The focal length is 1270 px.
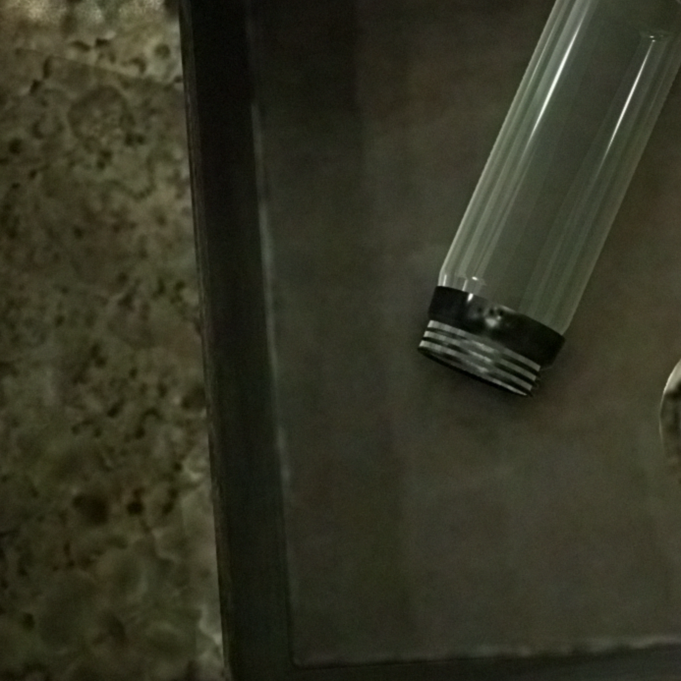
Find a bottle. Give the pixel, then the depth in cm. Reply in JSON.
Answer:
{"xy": [572, 134], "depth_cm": 59.8}

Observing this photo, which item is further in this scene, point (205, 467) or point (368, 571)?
point (368, 571)

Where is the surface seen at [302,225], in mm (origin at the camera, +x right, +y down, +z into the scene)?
(-20, -61, 677)

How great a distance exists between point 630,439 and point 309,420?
0.165 meters

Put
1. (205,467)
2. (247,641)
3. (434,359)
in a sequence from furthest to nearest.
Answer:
(434,359) > (247,641) > (205,467)

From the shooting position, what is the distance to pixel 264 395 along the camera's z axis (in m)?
0.645

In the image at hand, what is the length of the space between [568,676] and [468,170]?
0.267 m

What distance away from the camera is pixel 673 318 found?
2.128 ft

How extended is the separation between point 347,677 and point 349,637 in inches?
1.84

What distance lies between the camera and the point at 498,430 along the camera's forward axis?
65.2 centimetres

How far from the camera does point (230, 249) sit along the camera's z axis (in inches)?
23.32

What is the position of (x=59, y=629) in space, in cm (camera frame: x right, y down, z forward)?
(-11.4, 11.7, 51.2)

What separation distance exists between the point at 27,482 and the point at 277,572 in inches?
6.33

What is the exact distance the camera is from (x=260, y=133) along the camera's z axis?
0.685m

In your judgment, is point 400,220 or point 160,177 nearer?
point 160,177

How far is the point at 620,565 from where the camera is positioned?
2.088 feet

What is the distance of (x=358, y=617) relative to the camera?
64.9 centimetres

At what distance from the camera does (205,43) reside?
1.903 ft
